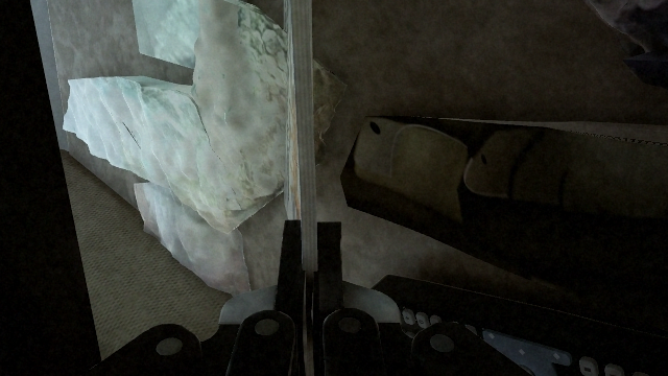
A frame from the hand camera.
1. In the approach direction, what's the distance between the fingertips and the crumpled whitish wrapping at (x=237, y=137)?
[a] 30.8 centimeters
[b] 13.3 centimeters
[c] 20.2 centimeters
[c] 20.2 centimeters
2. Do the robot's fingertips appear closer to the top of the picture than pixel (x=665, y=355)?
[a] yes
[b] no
[a] yes
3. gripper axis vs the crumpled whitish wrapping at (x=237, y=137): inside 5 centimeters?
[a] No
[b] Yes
[a] No
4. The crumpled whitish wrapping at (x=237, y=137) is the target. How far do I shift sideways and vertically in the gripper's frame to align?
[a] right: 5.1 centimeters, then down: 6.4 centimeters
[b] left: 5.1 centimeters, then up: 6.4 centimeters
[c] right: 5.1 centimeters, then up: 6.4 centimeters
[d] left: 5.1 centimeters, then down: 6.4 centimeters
[d] left: 5.1 centimeters, then down: 6.4 centimeters
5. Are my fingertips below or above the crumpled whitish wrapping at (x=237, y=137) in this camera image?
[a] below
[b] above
[a] below
